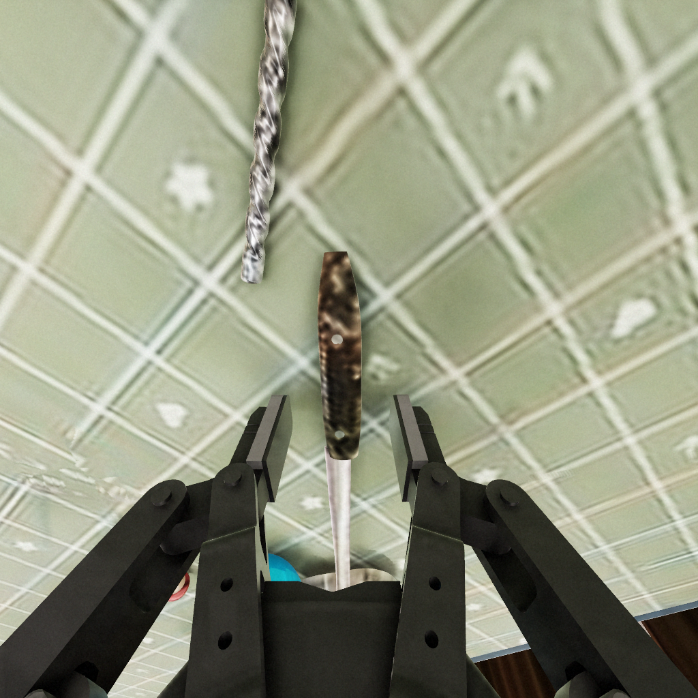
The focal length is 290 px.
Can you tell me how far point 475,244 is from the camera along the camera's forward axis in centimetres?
10.7

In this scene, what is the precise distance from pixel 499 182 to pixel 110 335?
0.163 metres

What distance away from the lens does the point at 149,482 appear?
175mm

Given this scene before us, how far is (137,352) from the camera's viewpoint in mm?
130

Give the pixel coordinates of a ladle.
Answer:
(346, 332)

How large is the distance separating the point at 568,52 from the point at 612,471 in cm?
19.6

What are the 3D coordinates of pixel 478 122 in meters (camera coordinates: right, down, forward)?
(0.039, -0.069, 0.089)

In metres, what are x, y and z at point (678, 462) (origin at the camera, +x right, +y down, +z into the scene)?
(0.183, 0.063, 0.163)

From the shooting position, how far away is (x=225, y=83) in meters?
0.085

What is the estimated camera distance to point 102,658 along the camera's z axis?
64mm

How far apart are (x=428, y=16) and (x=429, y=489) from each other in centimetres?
13.0

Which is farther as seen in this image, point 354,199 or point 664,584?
point 664,584

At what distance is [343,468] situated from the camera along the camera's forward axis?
0.456 feet

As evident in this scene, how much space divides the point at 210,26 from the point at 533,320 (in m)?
0.143

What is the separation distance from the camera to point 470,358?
13.1 centimetres

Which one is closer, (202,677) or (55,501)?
(202,677)

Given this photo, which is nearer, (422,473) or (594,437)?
(422,473)

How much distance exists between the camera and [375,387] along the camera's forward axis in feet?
0.456
